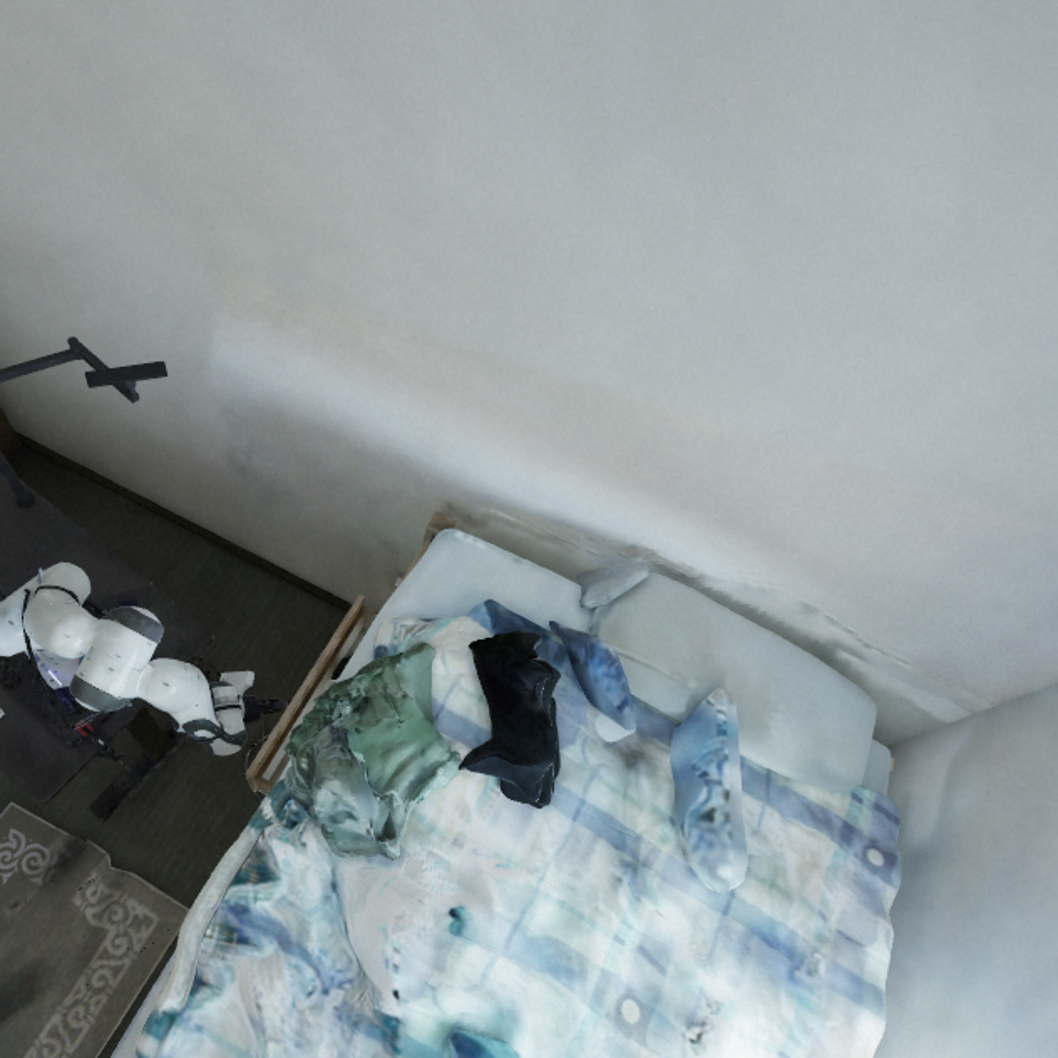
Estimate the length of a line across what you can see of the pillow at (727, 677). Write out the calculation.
Physical size: about 76.0 cm
Edges: (581, 597), (868, 754)
Size in pixels = sqrt((868 - 581)^2 + (754 - 597)^2) = 327 px
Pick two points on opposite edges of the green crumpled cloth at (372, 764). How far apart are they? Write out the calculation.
Physical size: about 38.2 cm
Edges: (351, 678), (395, 860)
Size in pixels = sqrt((395 - 351)^2 + (860 - 678)^2) = 187 px
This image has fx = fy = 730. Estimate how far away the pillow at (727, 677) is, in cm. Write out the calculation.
Distance from the camera = focal length * physical size / size in pixels = 730 * 76.0 / 327 = 169.7 cm
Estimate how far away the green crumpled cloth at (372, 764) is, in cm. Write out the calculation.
Distance from the camera = focal length * physical size / size in pixels = 730 * 38.2 / 187 = 149.1 cm
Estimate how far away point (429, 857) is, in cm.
148.1
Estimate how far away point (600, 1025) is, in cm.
141.3
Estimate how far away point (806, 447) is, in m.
1.403
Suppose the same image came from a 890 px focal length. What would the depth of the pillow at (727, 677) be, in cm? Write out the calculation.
Distance from the camera = focal length * physical size / size in pixels = 890 * 76.0 / 327 = 206.9 cm
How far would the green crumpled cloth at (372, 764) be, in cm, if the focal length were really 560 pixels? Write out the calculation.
Distance from the camera = focal length * physical size / size in pixels = 560 * 38.2 / 187 = 114.4 cm
